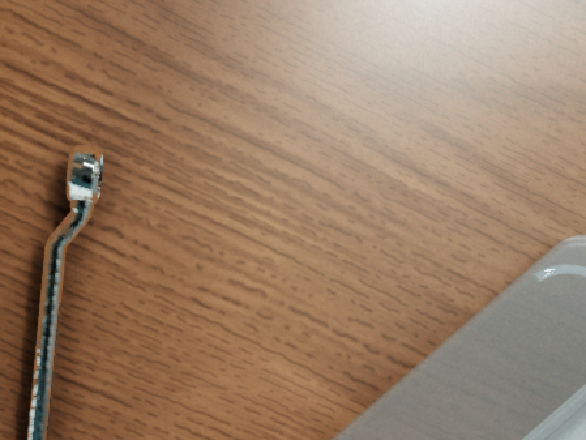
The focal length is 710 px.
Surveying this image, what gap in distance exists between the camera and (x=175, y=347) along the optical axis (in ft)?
0.79

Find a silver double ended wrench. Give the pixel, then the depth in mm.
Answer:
(46, 345), 216 mm

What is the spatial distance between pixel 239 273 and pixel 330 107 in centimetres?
6.5

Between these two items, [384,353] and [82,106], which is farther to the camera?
[384,353]

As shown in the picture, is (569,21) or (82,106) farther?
(569,21)

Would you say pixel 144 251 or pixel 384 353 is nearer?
pixel 144 251

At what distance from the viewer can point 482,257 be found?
265mm

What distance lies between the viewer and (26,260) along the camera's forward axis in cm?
22.6

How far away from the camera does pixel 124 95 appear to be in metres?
0.23

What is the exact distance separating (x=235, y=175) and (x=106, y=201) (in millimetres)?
45

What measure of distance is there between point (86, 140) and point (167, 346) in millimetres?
75

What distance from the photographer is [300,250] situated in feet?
0.82

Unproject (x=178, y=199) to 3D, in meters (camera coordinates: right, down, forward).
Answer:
(-0.039, -0.007, 0.238)

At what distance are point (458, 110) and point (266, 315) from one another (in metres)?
0.10

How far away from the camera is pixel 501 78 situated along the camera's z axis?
0.26 metres

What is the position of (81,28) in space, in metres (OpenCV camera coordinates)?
(-0.070, -0.064, 0.226)

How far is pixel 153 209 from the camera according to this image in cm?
23.6

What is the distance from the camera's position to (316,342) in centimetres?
25.3
